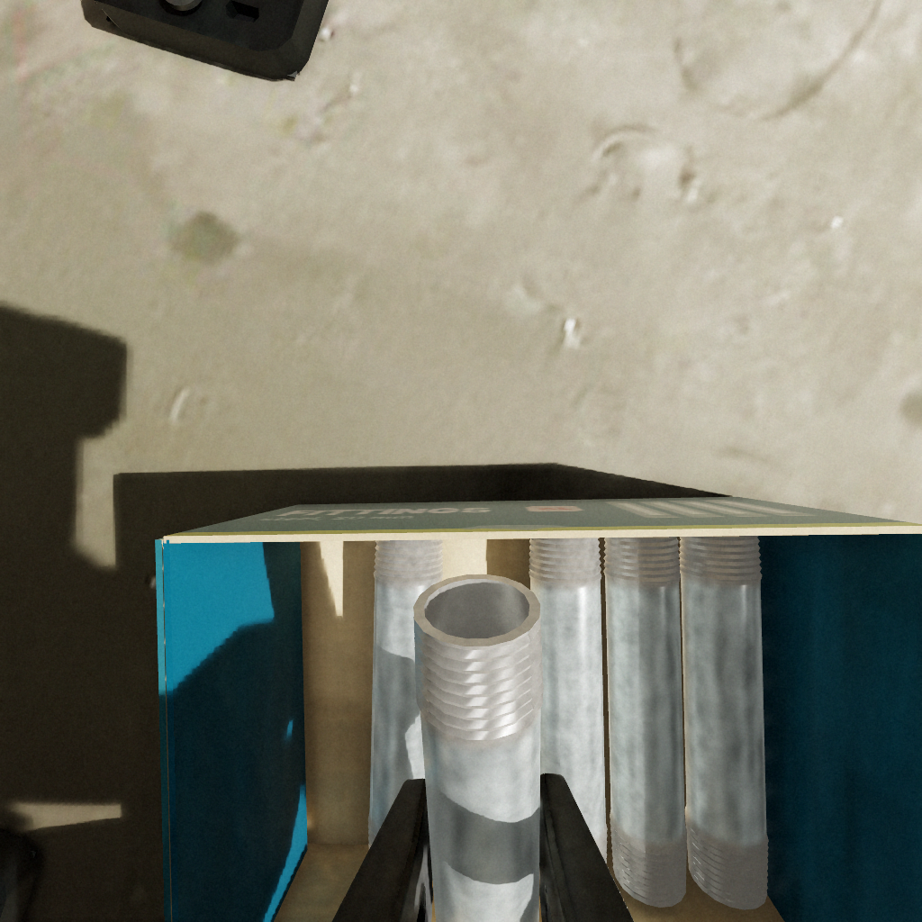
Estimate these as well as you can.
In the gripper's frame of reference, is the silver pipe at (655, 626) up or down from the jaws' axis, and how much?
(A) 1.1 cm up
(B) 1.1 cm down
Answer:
A
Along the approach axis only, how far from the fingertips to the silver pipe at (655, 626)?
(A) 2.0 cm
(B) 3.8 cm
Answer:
B
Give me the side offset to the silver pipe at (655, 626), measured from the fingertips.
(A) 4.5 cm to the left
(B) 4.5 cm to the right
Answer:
B
